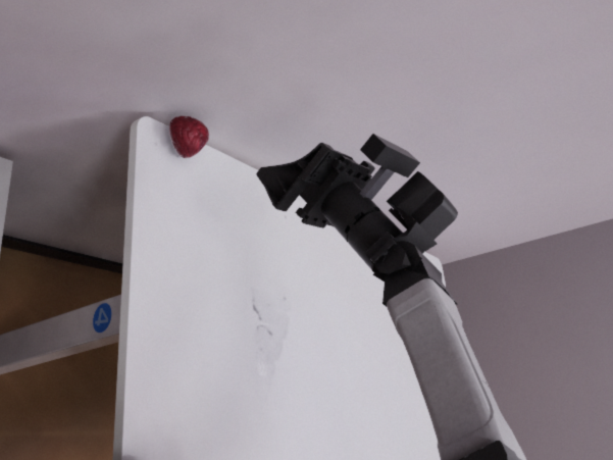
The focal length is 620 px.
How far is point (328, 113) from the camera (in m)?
1.122
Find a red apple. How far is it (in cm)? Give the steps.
Pixel: (184, 129)
Endpoints: (172, 120), (201, 149)
Apparent size = √((201 − 172)² + (149 − 120)²) = 41 px
True size ≈ 7.0 cm
Distance = focal length × true size / apparent size = 620 × 7.0 / 41 = 105.9 cm
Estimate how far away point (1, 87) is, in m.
0.962
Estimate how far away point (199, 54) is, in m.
0.934
